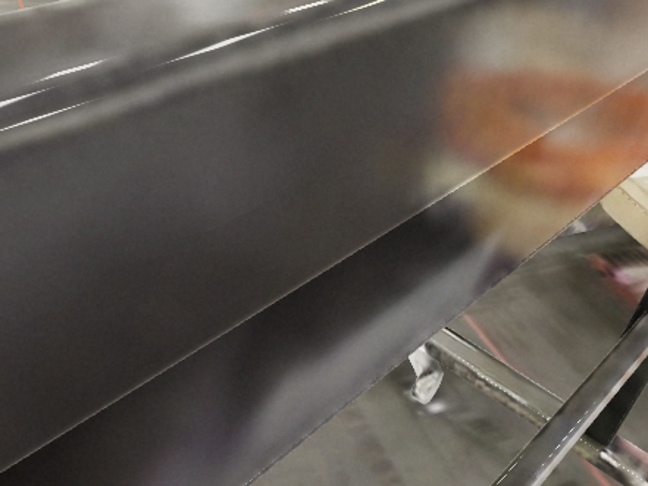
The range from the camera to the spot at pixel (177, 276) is 3.0 inches.
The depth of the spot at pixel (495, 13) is 4.1 inches.
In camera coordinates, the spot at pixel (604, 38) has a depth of 5.6 inches.
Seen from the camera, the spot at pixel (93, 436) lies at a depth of 3.7 inches.
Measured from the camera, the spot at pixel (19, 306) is 2.4 inches away.
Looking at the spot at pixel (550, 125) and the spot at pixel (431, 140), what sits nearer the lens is the spot at pixel (431, 140).
